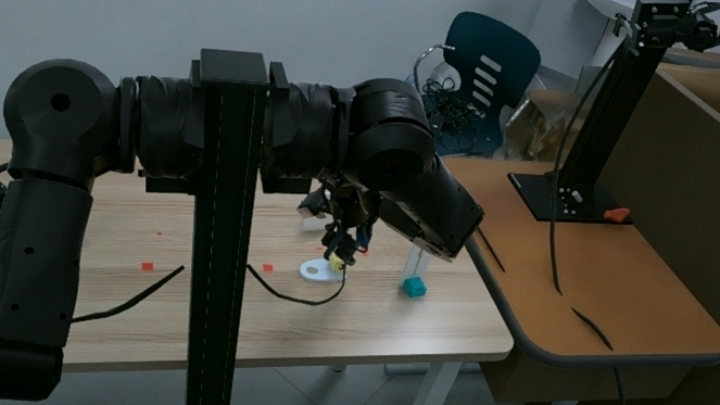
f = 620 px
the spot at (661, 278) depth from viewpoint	136.5 centimeters.
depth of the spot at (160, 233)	115.4 centimeters.
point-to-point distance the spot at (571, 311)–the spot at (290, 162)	82.5 centimeters.
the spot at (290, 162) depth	58.8 centimeters.
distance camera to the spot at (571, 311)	121.7 centimeters.
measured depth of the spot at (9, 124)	50.7 centimeters.
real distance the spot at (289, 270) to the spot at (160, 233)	25.8 centimeters.
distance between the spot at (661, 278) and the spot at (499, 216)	35.8 centimeters.
